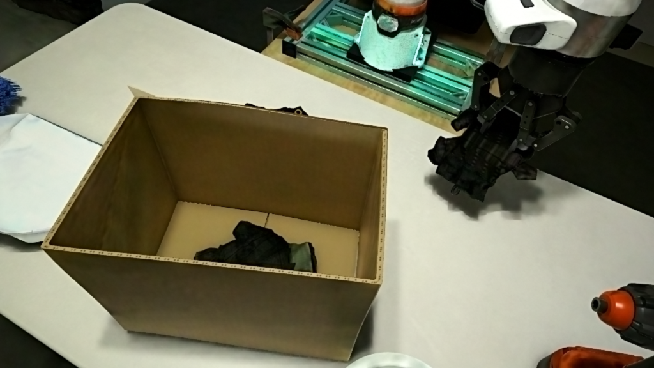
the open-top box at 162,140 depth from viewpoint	50.7 centimetres
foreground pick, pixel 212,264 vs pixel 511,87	pixel 212,264
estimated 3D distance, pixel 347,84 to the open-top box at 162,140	61.1 centimetres
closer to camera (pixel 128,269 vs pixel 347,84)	pixel 128,269
